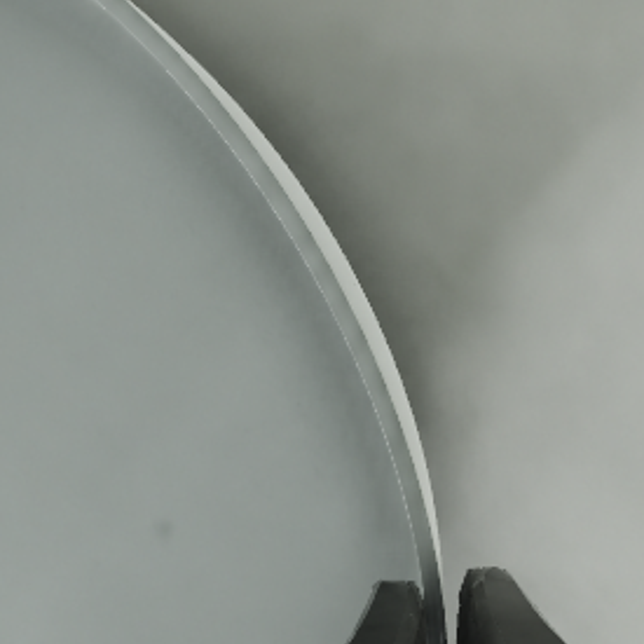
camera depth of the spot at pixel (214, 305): 5.4 inches
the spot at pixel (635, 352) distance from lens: 5.4 inches
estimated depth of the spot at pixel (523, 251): 5.6 inches
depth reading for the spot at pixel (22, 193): 5.8 inches
